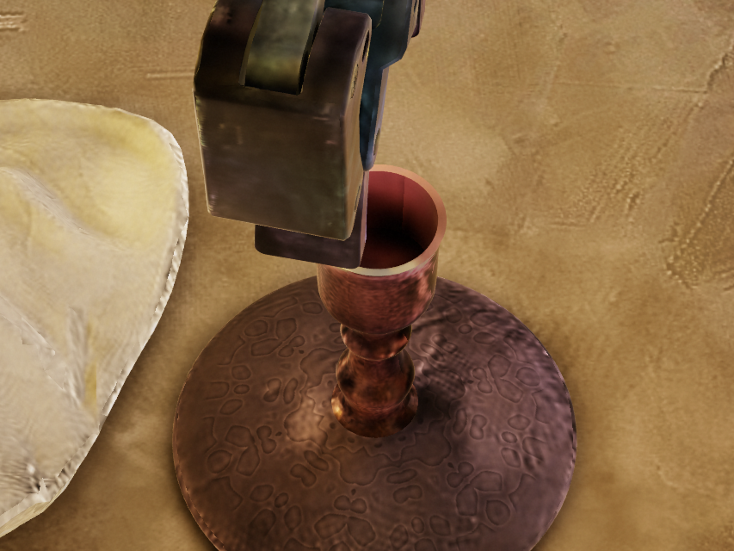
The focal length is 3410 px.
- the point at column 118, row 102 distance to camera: 34.0 inches
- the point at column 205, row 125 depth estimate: 23.3 inches
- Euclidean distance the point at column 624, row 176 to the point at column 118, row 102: 5.1 inches
